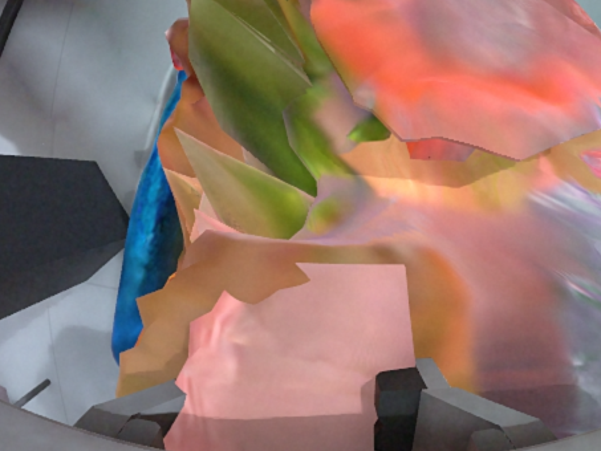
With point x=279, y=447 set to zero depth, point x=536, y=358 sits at 21 millimeters.
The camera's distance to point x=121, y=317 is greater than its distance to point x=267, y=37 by 219 millimeters.
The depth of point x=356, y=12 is 88 millimeters.
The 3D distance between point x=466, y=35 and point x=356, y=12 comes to 32 millimeters.
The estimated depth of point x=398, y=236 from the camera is 99 millimeters.
